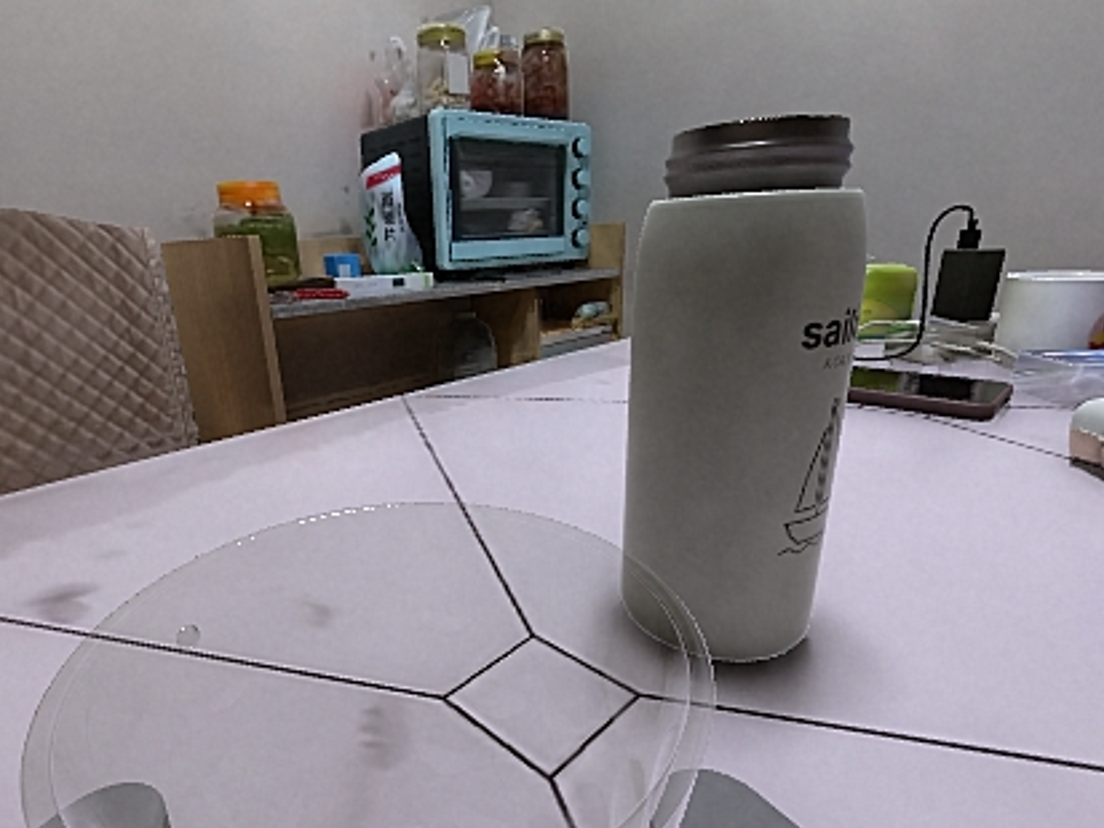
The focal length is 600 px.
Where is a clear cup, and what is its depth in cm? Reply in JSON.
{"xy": [495, 719], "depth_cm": 12.4}
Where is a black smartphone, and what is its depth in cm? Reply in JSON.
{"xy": [969, 407], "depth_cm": 42.0}
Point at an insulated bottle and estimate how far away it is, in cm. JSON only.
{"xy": [747, 393], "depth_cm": 16.9}
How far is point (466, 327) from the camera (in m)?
1.230
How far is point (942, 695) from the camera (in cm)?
18.3
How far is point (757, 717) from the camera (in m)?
0.178
